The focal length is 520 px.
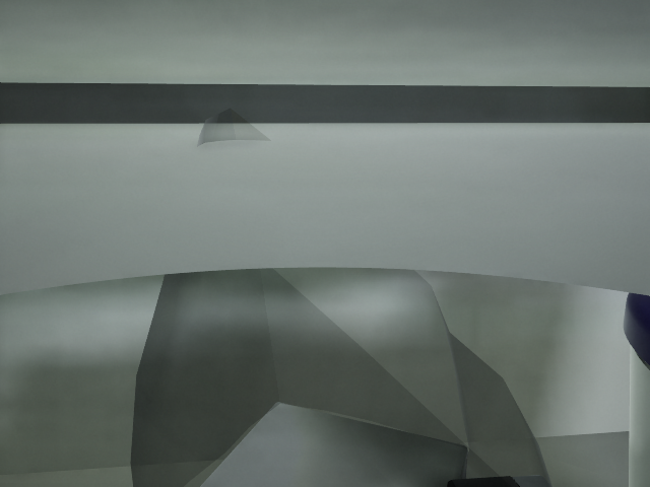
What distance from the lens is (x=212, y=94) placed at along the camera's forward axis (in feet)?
0.775

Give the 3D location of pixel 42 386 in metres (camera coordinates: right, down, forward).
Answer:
(-0.142, 0.071, 0.261)

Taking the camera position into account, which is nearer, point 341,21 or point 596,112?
point 341,21

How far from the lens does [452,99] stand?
0.816 feet

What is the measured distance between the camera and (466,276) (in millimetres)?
273

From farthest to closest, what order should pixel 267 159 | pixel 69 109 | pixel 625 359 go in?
pixel 625 359, pixel 69 109, pixel 267 159

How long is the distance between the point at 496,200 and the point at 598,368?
0.310 metres

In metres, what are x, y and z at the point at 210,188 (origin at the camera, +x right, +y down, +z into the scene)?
(-0.008, -0.004, 0.037)

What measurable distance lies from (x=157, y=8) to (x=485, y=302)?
247 mm

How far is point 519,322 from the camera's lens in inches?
11.13

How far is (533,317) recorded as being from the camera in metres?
0.283

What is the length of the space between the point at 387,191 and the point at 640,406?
0.101 meters

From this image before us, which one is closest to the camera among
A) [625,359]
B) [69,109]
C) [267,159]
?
[267,159]

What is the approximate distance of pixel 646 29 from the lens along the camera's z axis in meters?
0.079

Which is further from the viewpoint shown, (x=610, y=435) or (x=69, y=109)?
(x=610, y=435)

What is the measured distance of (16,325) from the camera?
0.828 feet

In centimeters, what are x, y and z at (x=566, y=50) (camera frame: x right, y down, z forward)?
(4.9, -3.9, 10.5)

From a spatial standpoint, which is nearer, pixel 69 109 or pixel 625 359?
pixel 69 109

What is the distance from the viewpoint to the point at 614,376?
0.978 ft

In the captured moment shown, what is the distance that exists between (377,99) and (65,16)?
0.622 feet

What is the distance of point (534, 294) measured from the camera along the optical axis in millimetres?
280

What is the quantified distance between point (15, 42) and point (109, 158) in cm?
5.4

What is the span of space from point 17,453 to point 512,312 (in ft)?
0.882
